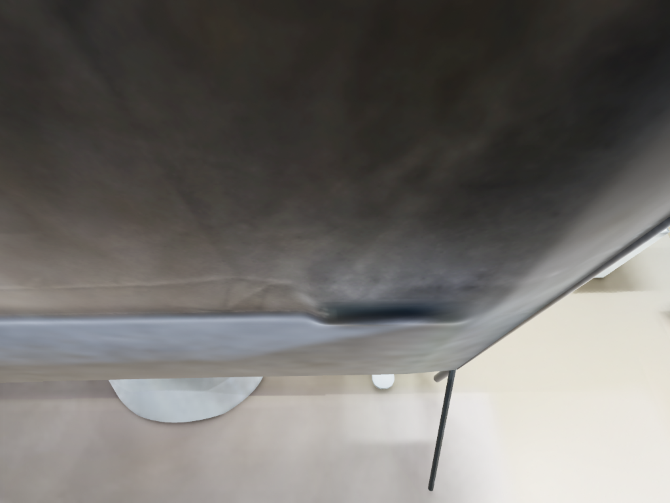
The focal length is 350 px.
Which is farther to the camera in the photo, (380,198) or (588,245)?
(588,245)

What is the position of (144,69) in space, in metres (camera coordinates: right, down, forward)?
(-0.080, -0.076, 0.147)

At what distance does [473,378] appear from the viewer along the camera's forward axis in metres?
1.152

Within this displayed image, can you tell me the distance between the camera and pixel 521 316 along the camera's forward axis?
0.478 meters

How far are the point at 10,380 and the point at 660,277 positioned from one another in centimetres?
204.0

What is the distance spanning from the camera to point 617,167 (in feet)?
0.646

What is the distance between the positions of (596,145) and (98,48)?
0.238 meters

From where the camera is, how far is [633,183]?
0.213 meters

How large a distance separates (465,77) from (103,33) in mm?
148

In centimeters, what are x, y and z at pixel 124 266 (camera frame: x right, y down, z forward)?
(-17.6, 1.2, 29.2)

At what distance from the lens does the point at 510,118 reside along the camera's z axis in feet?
0.560

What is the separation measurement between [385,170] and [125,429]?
1330 mm

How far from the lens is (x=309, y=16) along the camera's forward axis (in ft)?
0.426

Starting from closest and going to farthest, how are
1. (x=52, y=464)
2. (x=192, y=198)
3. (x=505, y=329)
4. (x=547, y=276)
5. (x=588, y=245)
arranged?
(x=192, y=198) → (x=588, y=245) → (x=547, y=276) → (x=505, y=329) → (x=52, y=464)

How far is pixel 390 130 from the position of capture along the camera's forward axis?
17.6cm

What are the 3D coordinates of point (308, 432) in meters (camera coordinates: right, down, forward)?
(-0.084, 0.572, 1.101)

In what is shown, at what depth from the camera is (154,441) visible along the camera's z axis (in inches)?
43.84

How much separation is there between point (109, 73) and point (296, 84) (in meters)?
0.079

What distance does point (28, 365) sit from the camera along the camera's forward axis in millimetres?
691

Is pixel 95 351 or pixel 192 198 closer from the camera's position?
pixel 192 198

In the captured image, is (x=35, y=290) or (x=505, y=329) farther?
(x=505, y=329)

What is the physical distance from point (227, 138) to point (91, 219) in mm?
126

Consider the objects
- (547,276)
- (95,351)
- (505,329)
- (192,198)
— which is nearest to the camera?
(192,198)
